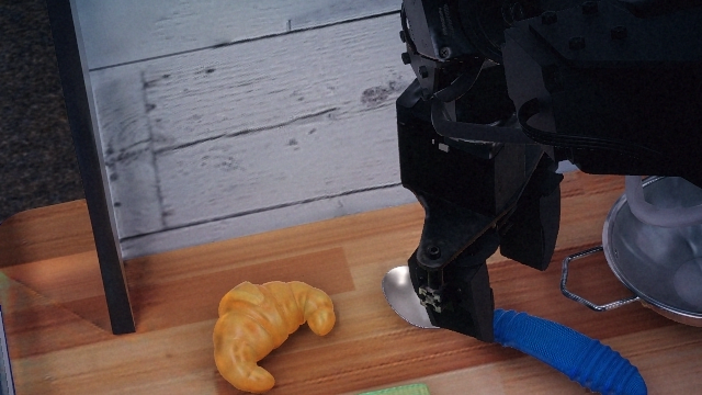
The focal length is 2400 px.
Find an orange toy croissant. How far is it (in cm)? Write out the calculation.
Position in the image: (239, 341)
Edges: (218, 370), (307, 284)
Apparent size = √((307 - 218)² + (370 - 284)²) = 124 px
Actual size ≈ 5.8 cm
Depth = focal length × actual size / apparent size = 2400 × 5.8 / 124 = 112.3 cm
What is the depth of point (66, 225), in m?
1.141
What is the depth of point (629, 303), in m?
1.048
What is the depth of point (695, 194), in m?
1.107
